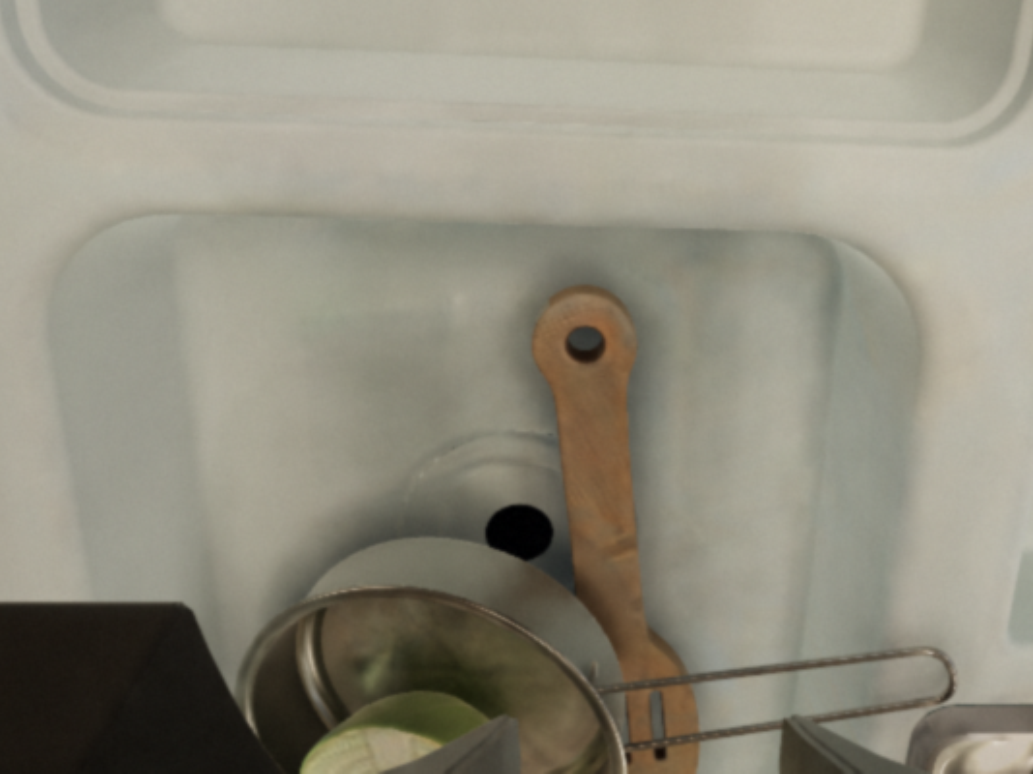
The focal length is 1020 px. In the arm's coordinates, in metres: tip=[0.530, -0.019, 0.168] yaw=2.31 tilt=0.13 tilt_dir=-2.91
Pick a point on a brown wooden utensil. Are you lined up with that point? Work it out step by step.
Brown wooden utensil: at (594, 511)
Where the gripper would land: (619, 415)
Gap right in the picture ≈ -0.007 m
Gap up in the picture ≈ -0.027 m
Picture right, in the arm's axes = (cos(yaw), sin(yaw)) = (cos(2.31), sin(2.31)) = (-0.674, 0.739)
Picture up, in the arm's axes = (-sin(yaw), cos(yaw)) = (-0.739, -0.674)
Move = gap right × picture right + gap up × picture up = -0.007 × (-0.674, 0.739) + (-0.027) × (-0.739, -0.674) = (0.025, 0.013) m
Goal = tip + move = (0.530, -0.019) + (0.025, 0.013) = (0.555, -0.006) m
Distance to move = √(0.025² + 0.013²) = 0.028 m
Lined up (within 0.02 m)? 0.028 ≥ 0.02, so no
